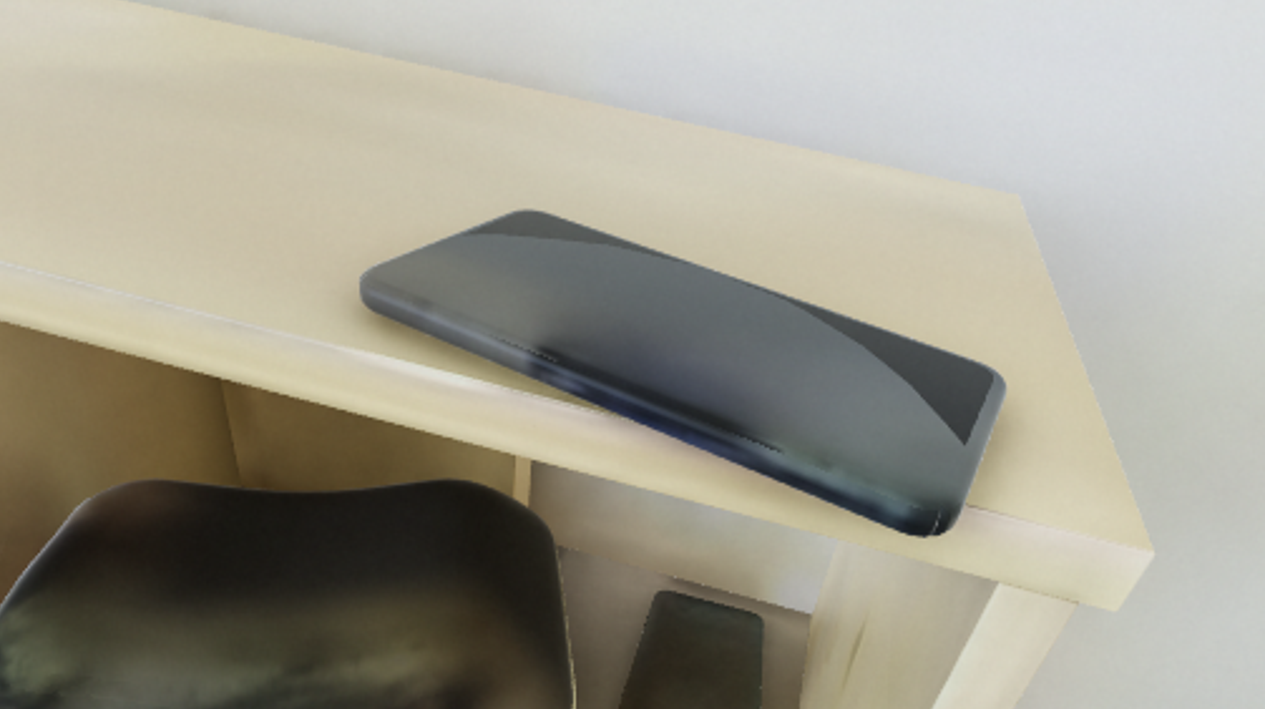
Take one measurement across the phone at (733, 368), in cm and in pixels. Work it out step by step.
Physical span ≈ 14.0 cm
Edge pixels: (419, 248), (980, 462)
Span in pixels = sqrt((980 - 419)^2 + (462 - 248)^2) = 600 px
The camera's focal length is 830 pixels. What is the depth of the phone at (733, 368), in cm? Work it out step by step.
Distance = focal length * physical span / span in pixels = 830 * 14.0 / 600 = 19.4 cm
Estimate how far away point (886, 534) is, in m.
0.17
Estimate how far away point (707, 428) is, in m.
0.16
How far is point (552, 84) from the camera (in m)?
0.41
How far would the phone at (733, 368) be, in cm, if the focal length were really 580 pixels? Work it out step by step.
Distance = focal length * physical span / span in pixels = 580 * 14.0 / 600 = 13.5 cm
